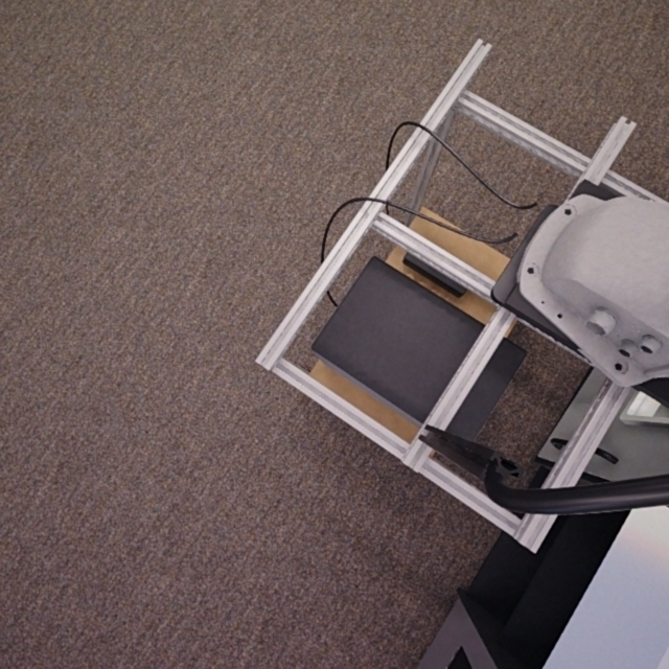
**Question:** farther from camera: the spot at pixel (156, 594) or the spot at pixel (423, 50)?
**Answer:** the spot at pixel (423, 50)

**Question:** farther from camera: the spot at pixel (537, 655) or the spot at pixel (119, 284)?
**Answer:** the spot at pixel (119, 284)

**Question:** farther from camera: the spot at pixel (360, 665) or the spot at pixel (548, 178)?
**Answer:** the spot at pixel (548, 178)

**Question:** please estimate depth for the spot at pixel (278, 178)
Give it in centimeters.
**Answer:** 107.6 cm

**Question:** What's the length of the vector from the spot at pixel (537, 655) to the spot at pixel (156, 594)? Give it in centimeters.
**Answer:** 78.7 cm

